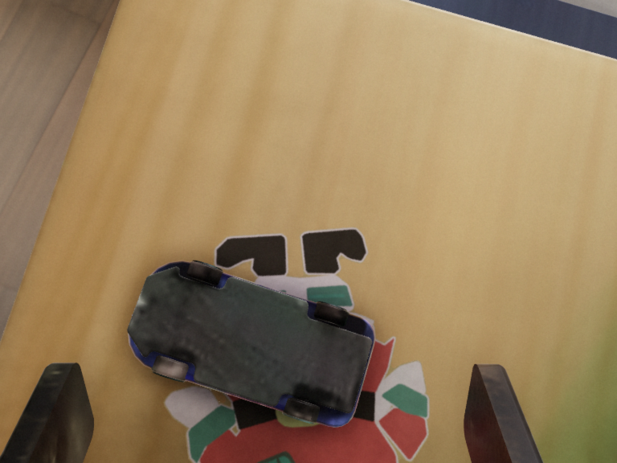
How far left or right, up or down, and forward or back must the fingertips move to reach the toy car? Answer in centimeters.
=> left: 0.2 centimetres, down: 1.7 centimetres and forward: 1.6 centimetres
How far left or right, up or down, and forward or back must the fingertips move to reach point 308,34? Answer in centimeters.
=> right: 0.7 centimetres, up: 5.2 centimetres and forward: 10.7 centimetres
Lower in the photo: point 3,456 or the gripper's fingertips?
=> point 3,456
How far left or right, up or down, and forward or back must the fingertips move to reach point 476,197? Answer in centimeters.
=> right: 6.4 centimetres, up: 0.6 centimetres and forward: 7.3 centimetres
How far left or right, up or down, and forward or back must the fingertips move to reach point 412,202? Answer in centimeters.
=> right: 4.2 centimetres, up: 0.5 centimetres and forward: 7.0 centimetres
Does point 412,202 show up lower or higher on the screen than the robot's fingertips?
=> higher
